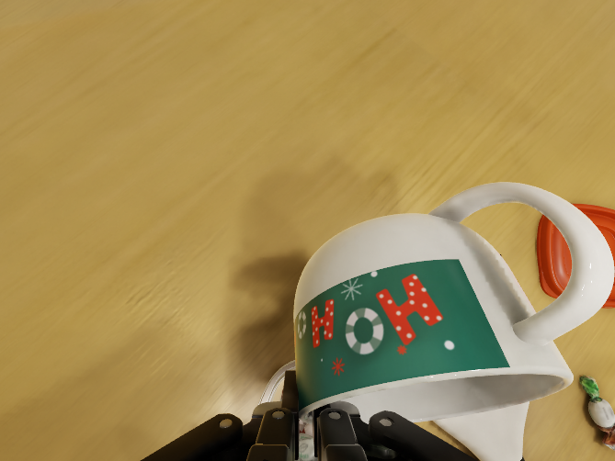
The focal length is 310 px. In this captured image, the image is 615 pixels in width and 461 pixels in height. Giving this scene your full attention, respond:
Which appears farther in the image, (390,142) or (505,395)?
(390,142)

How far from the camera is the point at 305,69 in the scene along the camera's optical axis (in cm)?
37.6

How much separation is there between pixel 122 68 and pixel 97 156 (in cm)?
10.9

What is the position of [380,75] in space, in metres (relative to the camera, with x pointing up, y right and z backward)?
(0.186, 0.088, -0.383)

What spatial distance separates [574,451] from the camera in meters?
0.31

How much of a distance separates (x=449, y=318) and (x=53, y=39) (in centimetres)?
49.0

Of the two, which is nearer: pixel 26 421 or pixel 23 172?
pixel 26 421

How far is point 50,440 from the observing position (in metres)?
0.27

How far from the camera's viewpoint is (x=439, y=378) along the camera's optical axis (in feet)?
0.32

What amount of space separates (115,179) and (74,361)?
184mm

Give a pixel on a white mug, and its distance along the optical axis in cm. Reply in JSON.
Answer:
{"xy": [397, 294], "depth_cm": 11.9}

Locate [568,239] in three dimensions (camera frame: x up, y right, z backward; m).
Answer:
(-0.003, 0.084, -0.101)

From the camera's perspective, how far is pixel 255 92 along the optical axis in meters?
0.36

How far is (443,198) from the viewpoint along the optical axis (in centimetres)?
35.5

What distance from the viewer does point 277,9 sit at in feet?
1.28

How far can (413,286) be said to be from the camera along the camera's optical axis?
11.9 centimetres

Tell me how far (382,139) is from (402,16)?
172mm

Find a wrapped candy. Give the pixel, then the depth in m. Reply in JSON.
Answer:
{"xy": [606, 416], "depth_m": 0.303}

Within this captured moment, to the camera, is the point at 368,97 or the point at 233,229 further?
the point at 368,97
